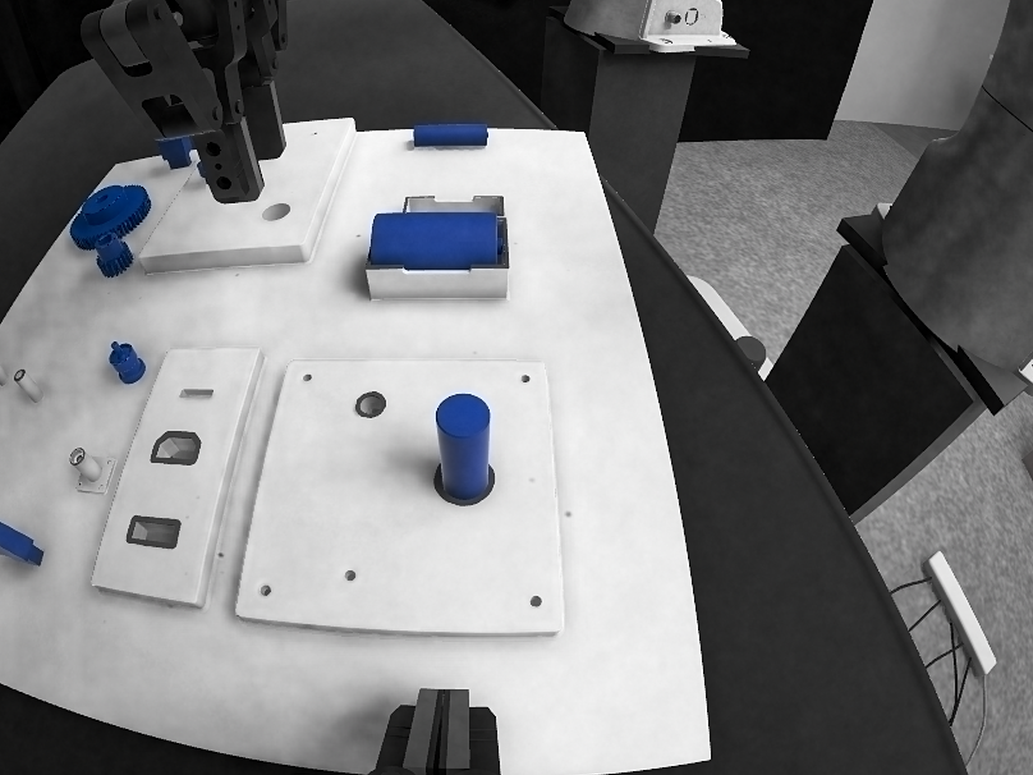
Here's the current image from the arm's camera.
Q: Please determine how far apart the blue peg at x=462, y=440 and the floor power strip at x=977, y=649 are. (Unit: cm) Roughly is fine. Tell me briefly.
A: The distance is about 134 cm.
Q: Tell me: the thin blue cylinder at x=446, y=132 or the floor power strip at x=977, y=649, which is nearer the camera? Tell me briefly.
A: That would be the thin blue cylinder.
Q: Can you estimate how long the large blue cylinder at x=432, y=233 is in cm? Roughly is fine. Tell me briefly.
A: Maybe 6 cm.
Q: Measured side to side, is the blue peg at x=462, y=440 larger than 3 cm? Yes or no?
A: no
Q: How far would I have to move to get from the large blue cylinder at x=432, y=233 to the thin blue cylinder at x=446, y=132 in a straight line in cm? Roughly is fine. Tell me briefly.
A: roughly 14 cm
